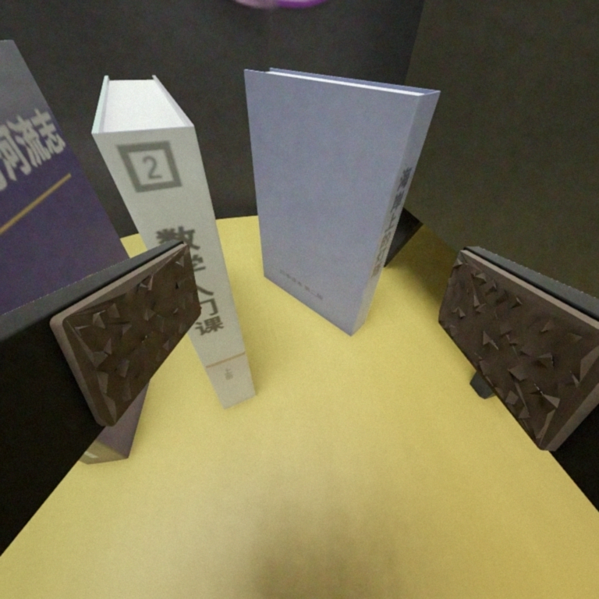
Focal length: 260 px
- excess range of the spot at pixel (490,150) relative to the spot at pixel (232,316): 3.9cm.
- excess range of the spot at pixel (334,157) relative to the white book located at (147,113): 9.5cm.
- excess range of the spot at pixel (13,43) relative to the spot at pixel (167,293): 8.7cm.
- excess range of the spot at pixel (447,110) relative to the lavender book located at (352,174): 3.9cm.
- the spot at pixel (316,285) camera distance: 33.3cm.
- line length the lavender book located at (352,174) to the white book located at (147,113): 15.0cm.
